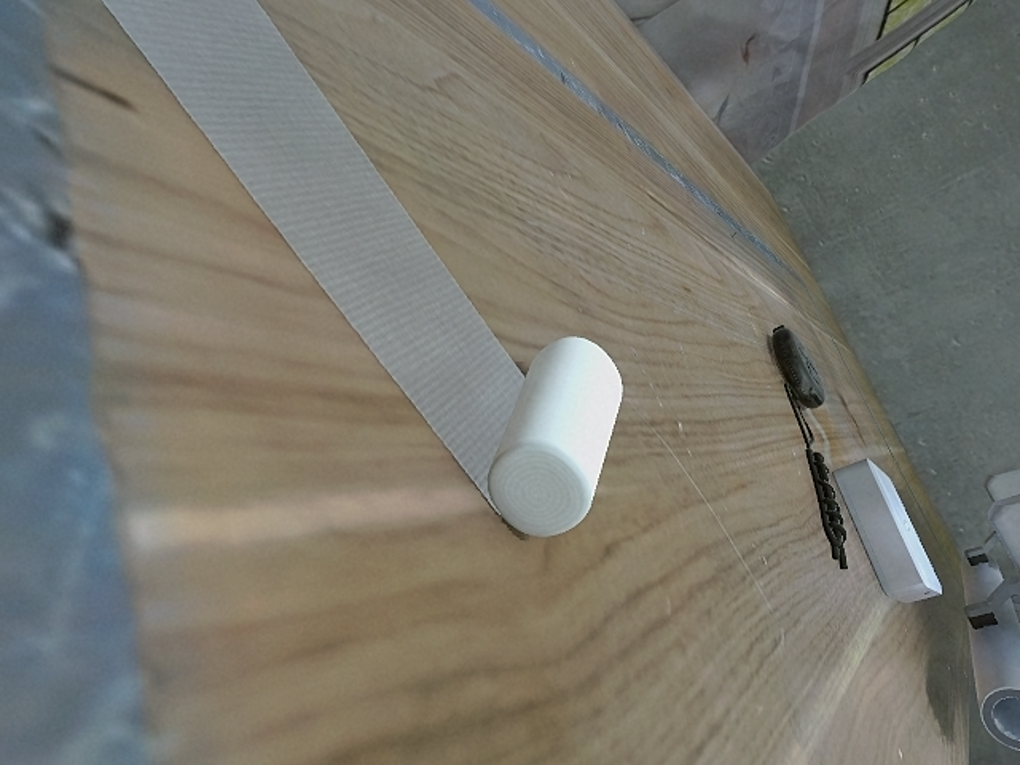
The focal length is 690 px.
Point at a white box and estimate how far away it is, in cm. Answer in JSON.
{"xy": [882, 515], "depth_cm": 49.7}
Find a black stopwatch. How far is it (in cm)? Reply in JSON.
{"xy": [789, 364], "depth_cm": 52.9}
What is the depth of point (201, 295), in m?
0.123
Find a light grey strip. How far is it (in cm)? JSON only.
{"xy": [448, 373], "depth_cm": 17.3}
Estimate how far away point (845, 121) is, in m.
1.218
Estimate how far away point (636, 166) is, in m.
0.460
